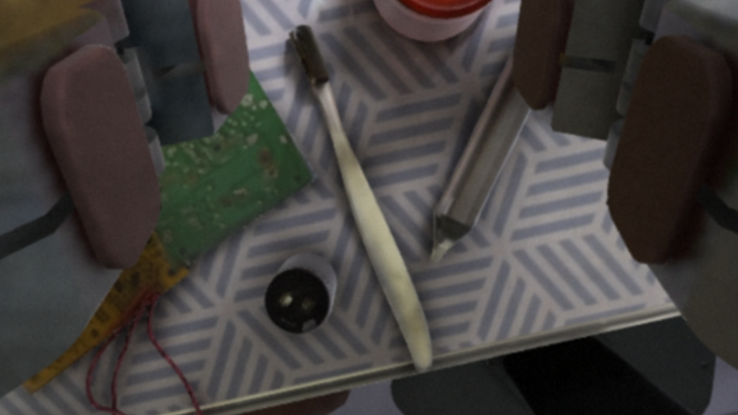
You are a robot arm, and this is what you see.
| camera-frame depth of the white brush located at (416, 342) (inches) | 11 |
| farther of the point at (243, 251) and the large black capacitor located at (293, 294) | point at (243, 251) |
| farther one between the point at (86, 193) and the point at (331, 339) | point at (331, 339) |
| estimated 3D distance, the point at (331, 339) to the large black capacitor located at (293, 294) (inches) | 2 |
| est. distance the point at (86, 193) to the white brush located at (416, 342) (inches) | 9 |
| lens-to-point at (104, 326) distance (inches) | 11 |
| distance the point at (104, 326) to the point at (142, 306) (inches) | 1 |
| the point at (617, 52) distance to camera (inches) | 4 |
